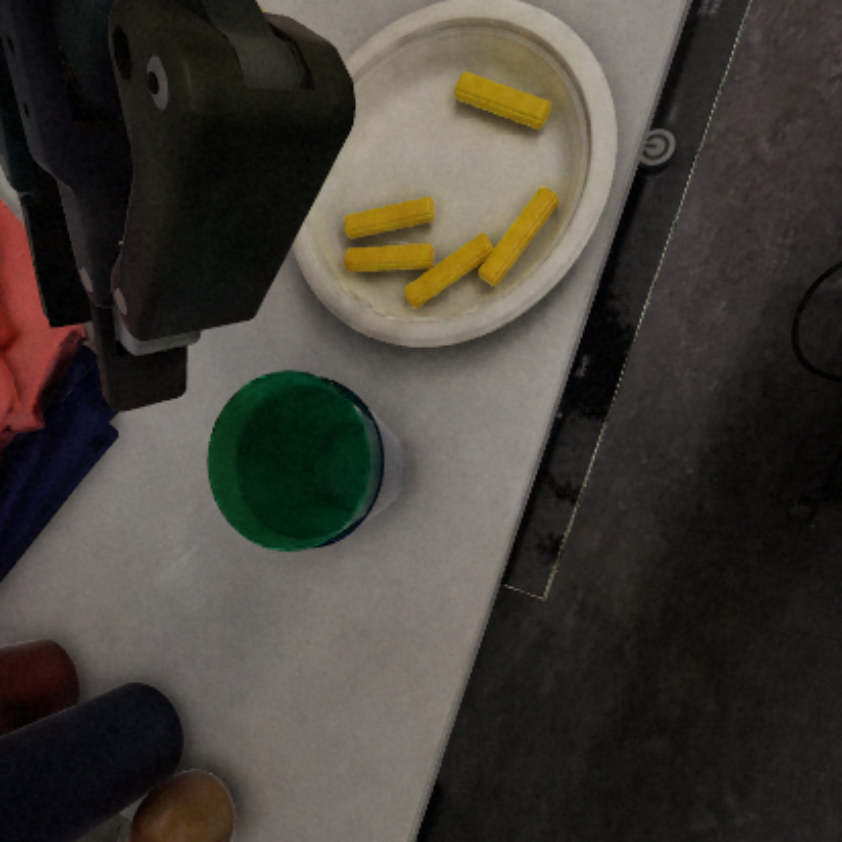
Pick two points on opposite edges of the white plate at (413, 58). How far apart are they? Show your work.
Actual size ≈ 17.7 cm
Opposite edges: (414, 347), (512, 0)
Size in pixels = √((512 - 414)² + (347 - 0)²) = 361 px
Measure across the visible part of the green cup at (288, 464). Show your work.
Actual size ≈ 7.9 cm
Opposite edges: (230, 523), (351, 402)
Size in pixels = √((351 - 230)² + (523 - 402)²) = 171 px
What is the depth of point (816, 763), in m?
0.991
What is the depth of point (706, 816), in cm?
105.2
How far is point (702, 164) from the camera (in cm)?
103.5
